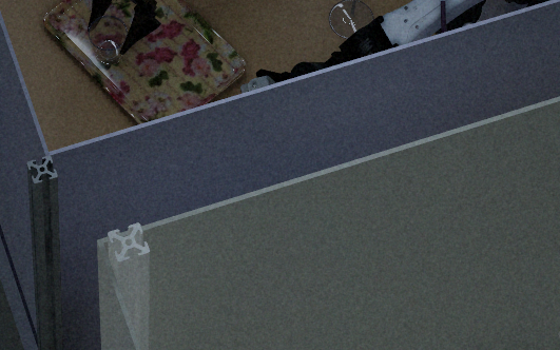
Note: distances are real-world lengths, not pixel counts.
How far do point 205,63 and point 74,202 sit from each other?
3.107ft

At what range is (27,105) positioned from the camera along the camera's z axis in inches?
118.77

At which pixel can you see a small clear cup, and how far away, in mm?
(113, 34), 4015 mm

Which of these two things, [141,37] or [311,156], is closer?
[311,156]

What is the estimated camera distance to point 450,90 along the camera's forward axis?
3.238m

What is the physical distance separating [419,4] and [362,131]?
1.534 ft

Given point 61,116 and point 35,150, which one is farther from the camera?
point 61,116

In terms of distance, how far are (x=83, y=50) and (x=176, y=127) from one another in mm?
1042

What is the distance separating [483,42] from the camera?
10.283ft

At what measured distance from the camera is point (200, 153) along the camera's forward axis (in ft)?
10.298

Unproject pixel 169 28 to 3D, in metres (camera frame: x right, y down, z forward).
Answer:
(-0.183, -0.241, 4.074)

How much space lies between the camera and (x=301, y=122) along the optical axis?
3163 mm

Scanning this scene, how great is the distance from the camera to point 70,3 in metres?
4.079

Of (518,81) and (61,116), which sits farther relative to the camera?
(61,116)

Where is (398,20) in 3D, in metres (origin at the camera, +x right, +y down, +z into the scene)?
(0.176, -0.230, 3.683)

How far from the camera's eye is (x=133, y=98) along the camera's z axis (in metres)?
4.020

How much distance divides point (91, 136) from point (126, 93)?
95mm

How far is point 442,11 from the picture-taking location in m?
3.648
